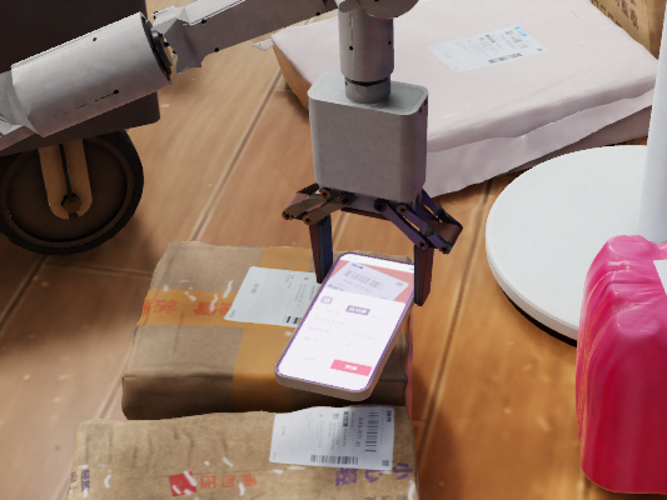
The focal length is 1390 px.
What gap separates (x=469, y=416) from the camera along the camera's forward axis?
4.243ft

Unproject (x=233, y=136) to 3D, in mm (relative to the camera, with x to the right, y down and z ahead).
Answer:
(-122, -138, 1690)

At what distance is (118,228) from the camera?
149.6 cm

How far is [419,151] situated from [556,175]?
1.698 feet

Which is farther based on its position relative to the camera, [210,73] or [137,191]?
[210,73]

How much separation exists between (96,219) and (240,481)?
49.4 centimetres

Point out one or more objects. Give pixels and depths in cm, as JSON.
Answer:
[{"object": "smartphone", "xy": [366, 284], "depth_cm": 114.7}]

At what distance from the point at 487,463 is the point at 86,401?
15.13 inches

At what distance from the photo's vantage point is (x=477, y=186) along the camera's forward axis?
158.8 cm

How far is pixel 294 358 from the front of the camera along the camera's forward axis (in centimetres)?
107.9

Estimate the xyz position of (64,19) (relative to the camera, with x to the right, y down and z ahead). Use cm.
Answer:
(-24.3, -20.8, 125.5)

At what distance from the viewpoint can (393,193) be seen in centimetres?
106.1

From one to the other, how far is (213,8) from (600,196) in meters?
0.69

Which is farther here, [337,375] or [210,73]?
[210,73]

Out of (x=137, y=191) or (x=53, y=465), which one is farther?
(x=137, y=191)

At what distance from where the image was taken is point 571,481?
4.018 feet

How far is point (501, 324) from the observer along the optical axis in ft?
4.58

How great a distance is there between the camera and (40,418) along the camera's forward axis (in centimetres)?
131.1
